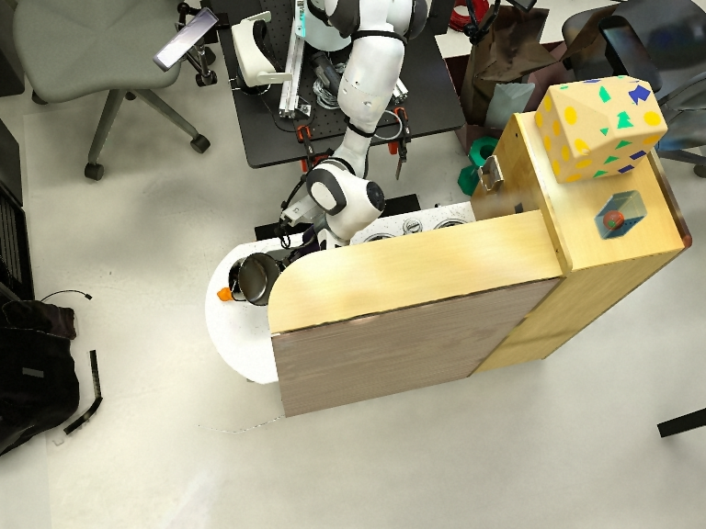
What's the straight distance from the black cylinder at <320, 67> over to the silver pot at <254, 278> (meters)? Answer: Approximately 0.59 m.
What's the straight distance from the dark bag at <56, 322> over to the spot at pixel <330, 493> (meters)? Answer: Approximately 1.01 m.
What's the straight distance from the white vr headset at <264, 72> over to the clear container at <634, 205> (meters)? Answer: Approximately 0.94 m.
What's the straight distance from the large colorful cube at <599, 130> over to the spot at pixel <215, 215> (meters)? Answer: Approximately 1.52 m.
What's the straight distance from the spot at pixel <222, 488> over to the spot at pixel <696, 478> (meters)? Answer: Approximately 1.53 m.
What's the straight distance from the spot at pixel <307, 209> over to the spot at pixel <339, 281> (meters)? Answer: Approximately 0.28 m.
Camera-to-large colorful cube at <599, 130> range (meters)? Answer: Approximately 1.44 m.
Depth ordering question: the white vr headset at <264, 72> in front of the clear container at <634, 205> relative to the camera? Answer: No.
